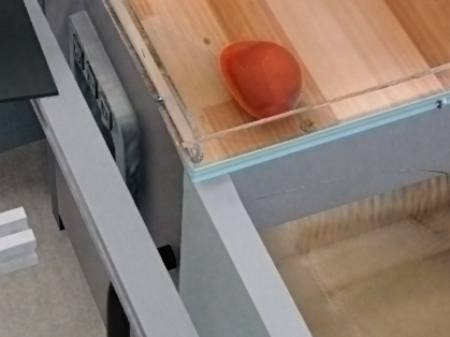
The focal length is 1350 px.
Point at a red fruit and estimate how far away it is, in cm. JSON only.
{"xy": [269, 93], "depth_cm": 66.3}
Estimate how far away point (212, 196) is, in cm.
67.5
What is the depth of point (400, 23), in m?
0.733
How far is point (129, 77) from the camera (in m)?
0.835
